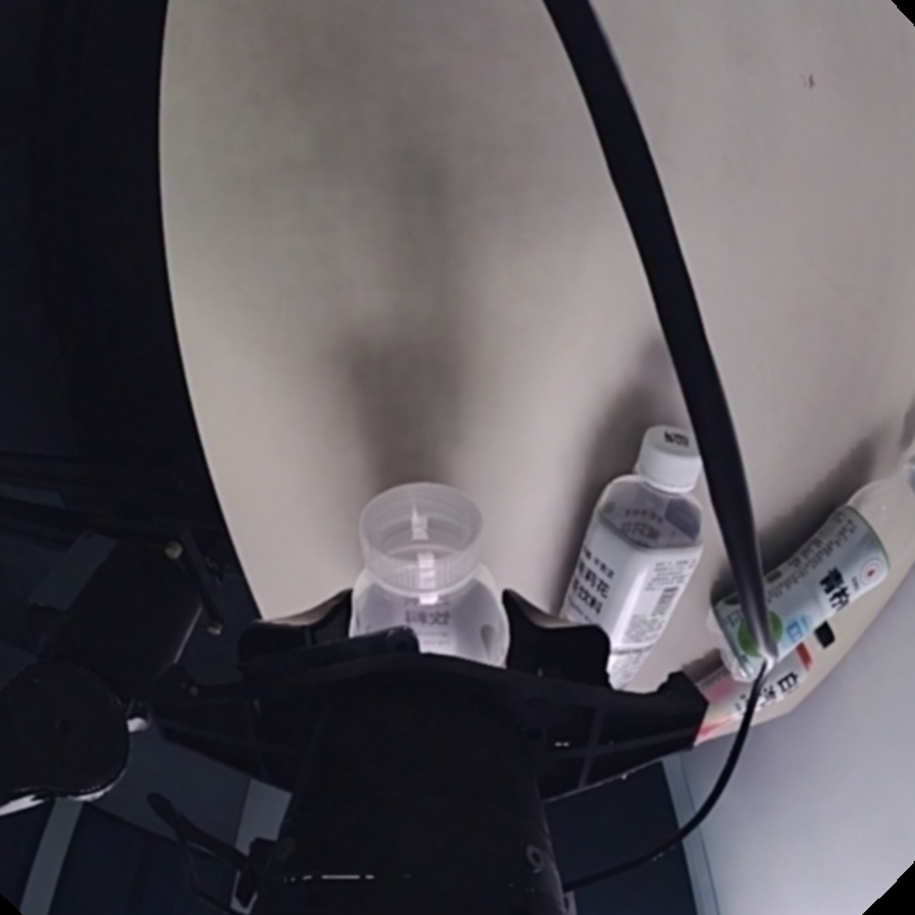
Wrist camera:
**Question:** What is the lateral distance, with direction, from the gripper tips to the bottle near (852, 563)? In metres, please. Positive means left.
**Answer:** -0.284

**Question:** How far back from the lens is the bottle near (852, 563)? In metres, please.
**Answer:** 0.194

